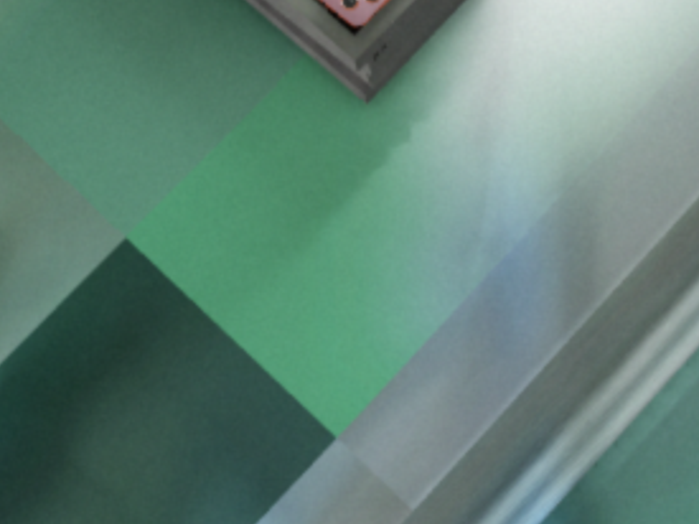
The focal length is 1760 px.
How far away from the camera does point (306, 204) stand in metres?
1.827

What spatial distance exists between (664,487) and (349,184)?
1.462 ft

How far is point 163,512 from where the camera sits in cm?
176.7

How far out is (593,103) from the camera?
5.984 feet

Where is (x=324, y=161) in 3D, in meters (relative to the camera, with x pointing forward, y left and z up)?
(1.836, 0.026, 0.105)

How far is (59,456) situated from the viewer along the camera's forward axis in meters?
1.790

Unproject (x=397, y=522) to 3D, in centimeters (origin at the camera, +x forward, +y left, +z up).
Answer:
(174.1, -4.8, -25.7)

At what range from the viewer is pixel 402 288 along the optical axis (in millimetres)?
1797

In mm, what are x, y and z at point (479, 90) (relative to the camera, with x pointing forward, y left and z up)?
(1838, -136, 180)

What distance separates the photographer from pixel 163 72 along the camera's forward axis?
1.874 meters

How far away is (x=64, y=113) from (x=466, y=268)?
45.8cm

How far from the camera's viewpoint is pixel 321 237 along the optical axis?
1.817 m

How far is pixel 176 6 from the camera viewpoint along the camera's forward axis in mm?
1891

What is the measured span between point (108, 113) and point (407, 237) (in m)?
0.347

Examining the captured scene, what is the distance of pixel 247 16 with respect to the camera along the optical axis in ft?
6.170

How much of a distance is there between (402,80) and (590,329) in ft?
1.087
